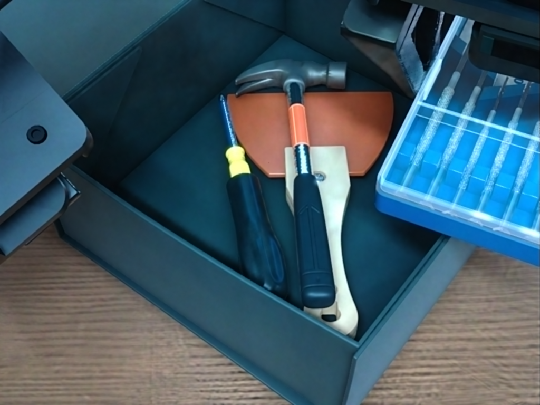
(1) Tell me how much more distant pixel [194, 40] is than pixel [131, 236]. Report lengths in cm.
Solution: By about 7.8cm.
(2) Depth reading at pixel [479, 275], in cm?
Solution: Approximately 42.5cm.
(3) Camera distance of pixel [415, 222], in cm?
Solution: Maybe 31.5cm.
(4) Quick one: depth of pixel [327, 351], in cm?
Solution: 32.9cm, roughly.
(5) How distant is pixel [194, 40] from pixel [140, 56], in cm?
Solution: Best guess: 4.6cm.
(6) Depth to pixel [140, 56], please. Report lengths in cm.
Solution: Somewhere near 41.4cm.
(7) How far off is pixel [115, 329] from whoever took this picture, in cm?
Solution: Depth: 40.6cm.
(8) Kindly provide the distance between pixel [479, 275] and pixel [131, 236]. Report lengths in cm.
Solution: That's roughly 17.9cm.
